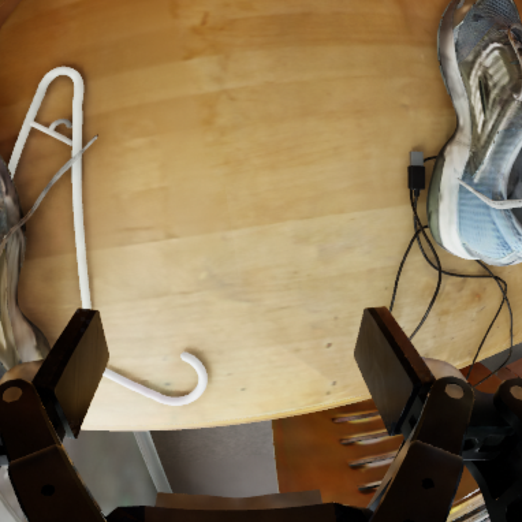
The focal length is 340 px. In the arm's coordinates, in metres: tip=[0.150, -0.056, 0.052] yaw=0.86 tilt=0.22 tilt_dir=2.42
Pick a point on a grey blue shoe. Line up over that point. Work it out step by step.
Grey blue shoe: pixel (481, 32)
Going straight down, the gripper lands at: (228, 241)
Error right in the picture: about 0.203 m
Error up in the picture: about 0.178 m
Picture right, in the arm's axes = (cos(yaw), sin(yaw)) = (cos(0.86), sin(0.86)) = (0.652, 0.758)
Picture up, in the arm's axes = (-sin(yaw), cos(yaw)) = (-0.758, 0.652)
Move = error right * picture right + error up * picture up = 0.203 * (0.652, 0.758) + 0.178 * (-0.758, 0.652) = (-0.003, 0.270) m
Goal = tip + move = (0.150, -0.056) + (-0.003, 0.270) = (0.147, 0.214) m
Distance to move = sqrt((-0.003)^2 + 0.270^2) = 0.270 m
Lined up to begin with (within 0.02 m)? 0.270 >= 0.02, so no
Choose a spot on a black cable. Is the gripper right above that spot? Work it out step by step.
Black cable: pixel (413, 179)
Going straight down, the gripper lands at: (228, 241)
Error right in the picture: about 0.154 m
Error up in the picture: about 0.053 m
Picture right, in the arm's axes = (cos(yaw), sin(yaw)) = (cos(0.86), sin(0.86)) = (0.652, 0.758)
Picture up, in the arm's axes = (-sin(yaw), cos(yaw)) = (-0.758, 0.652)
Move = error right * picture right + error up * picture up = 0.154 * (0.652, 0.758) + 0.053 * (-0.758, 0.652) = (0.060, 0.151) m
Goal = tip + move = (0.150, -0.056) + (0.060, 0.151) = (0.210, 0.095) m
Distance to move = sqrt(0.060^2 + 0.151^2) = 0.162 m
Lined up (within 0.02 m)? 0.162 >= 0.02, so no
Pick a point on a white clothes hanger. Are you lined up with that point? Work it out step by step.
White clothes hanger: pixel (78, 108)
Going straight down, the gripper lands at: (228, 241)
Error right in the picture: about -0.120 m
Error up in the picture: about 0.109 m
Picture right, in the arm's axes = (cos(yaw), sin(yaw)) = (cos(0.86), sin(0.86)) = (0.652, 0.758)
Picture up, in the arm's axes = (-sin(yaw), cos(yaw)) = (-0.758, 0.652)
Move = error right * picture right + error up * picture up = -0.120 * (0.652, 0.758) + 0.109 * (-0.758, 0.652) = (-0.161, -0.020) m
Goal = tip + move = (0.150, -0.056) + (-0.161, -0.020) = (-0.011, -0.076) m
Distance to move = sqrt((-0.161)^2 + (-0.020)^2) = 0.162 m
Lined up (within 0.02 m)? 0.162 >= 0.02, so no
